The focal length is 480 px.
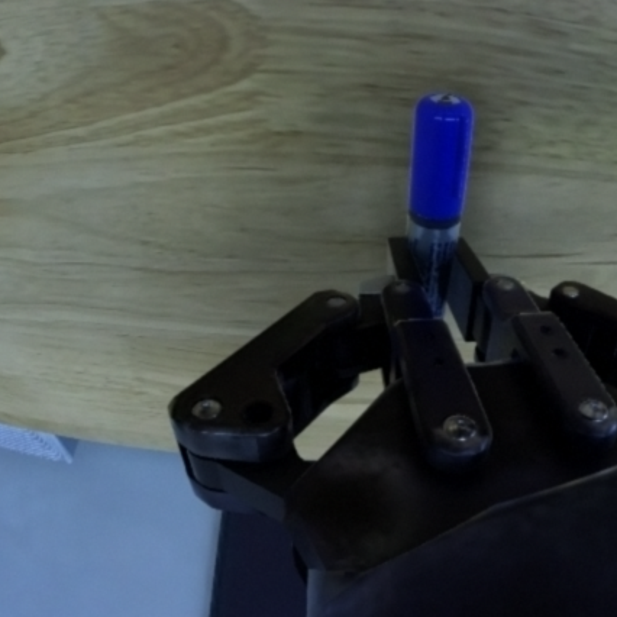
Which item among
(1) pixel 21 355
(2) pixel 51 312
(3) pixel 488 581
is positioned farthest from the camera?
(1) pixel 21 355

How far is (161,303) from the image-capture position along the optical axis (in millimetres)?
210

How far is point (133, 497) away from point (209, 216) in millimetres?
829

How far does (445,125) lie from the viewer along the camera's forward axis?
0.386 feet

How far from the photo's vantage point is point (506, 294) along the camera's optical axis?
0.120 metres

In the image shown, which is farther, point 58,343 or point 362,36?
point 58,343

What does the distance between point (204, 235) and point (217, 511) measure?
77.2 centimetres

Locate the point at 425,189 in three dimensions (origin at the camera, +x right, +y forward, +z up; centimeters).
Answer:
(3.4, 13.4, 3.5)

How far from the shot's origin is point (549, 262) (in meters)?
0.187

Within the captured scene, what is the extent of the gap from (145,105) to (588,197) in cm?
17.1

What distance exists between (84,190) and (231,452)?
131 millimetres

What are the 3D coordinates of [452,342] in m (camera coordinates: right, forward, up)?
(0.030, 0.096, -0.007)

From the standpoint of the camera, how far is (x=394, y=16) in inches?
4.78

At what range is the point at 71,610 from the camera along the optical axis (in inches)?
26.11

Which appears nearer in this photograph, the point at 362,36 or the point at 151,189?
the point at 362,36

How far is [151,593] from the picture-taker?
2.315ft

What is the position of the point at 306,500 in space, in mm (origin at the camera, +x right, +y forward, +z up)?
(0, 73, -31)

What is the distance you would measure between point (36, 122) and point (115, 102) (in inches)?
1.38

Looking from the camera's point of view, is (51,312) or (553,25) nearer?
(553,25)

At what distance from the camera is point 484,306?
0.420 ft

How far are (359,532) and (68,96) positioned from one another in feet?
0.519

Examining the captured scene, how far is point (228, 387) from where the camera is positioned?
0.309ft

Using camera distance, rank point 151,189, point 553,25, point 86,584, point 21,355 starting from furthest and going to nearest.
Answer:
point 86,584, point 21,355, point 151,189, point 553,25
